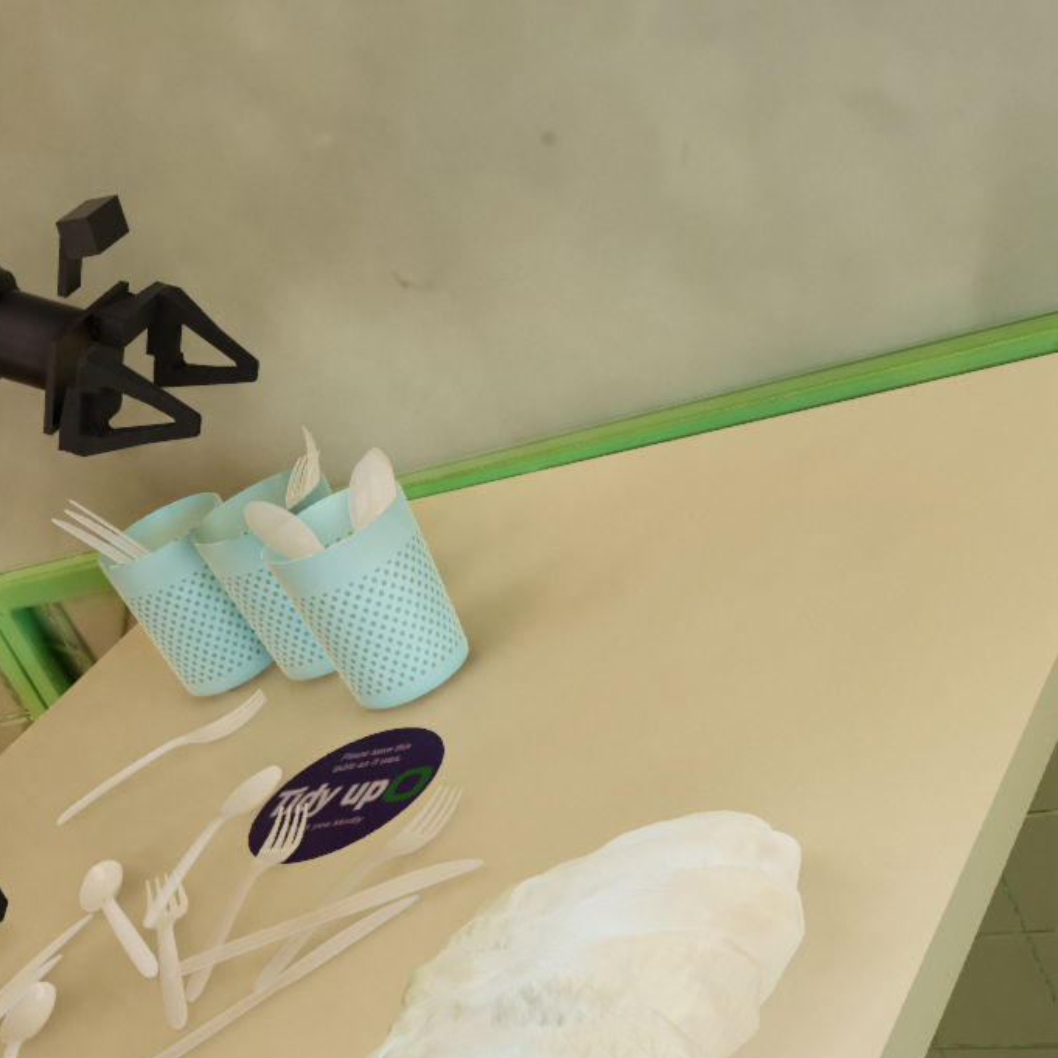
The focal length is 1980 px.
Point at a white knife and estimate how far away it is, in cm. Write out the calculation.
Position in the image: (348, 904)
Edge pixels: (169, 971), (473, 859)
Size in the image = √((473 - 169)² + (971 - 859)²) = 324 px
Physical size ≈ 16.2 cm
Depth = focal length × physical size / size in the image = 1980 × 16.2 / 324 = 99.0 cm
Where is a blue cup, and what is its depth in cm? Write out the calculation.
Position in the image: (341, 598)
Edge pixels: (320, 500), (418, 697)
Size in the image = √((418 - 320)² + (697 - 500)²) = 220 px
Physical size ≈ 13.7 cm
Depth = focal length × physical size / size in the image = 1980 × 13.7 / 220 = 123.3 cm
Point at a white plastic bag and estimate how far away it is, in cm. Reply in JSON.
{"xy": [623, 929], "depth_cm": 75.2}
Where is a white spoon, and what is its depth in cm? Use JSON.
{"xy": [289, 535], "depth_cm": 118.0}
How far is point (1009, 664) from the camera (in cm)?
89.4
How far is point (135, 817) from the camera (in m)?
1.198
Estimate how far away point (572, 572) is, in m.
1.220
